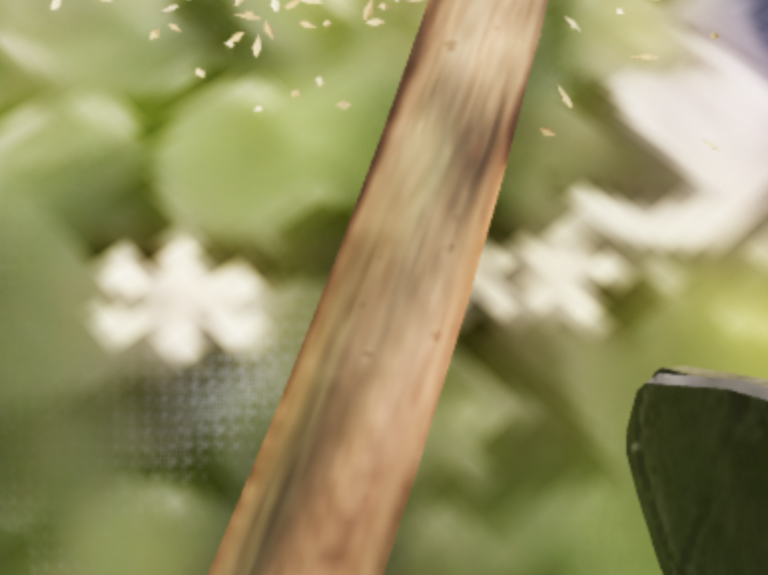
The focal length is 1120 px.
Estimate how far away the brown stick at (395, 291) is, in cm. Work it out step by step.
Physical size ≈ 1.8 cm
Opposite edges: (332, 267), (462, 317)
Size in the image = √((462 - 332)² + (317 - 267)²) = 139 px
Distance = focal length · physical size / size in the image = 1120 · 1.8 / 139 = 14.5 cm
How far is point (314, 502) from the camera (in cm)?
13.1
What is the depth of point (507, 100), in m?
0.169
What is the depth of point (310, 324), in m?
0.147
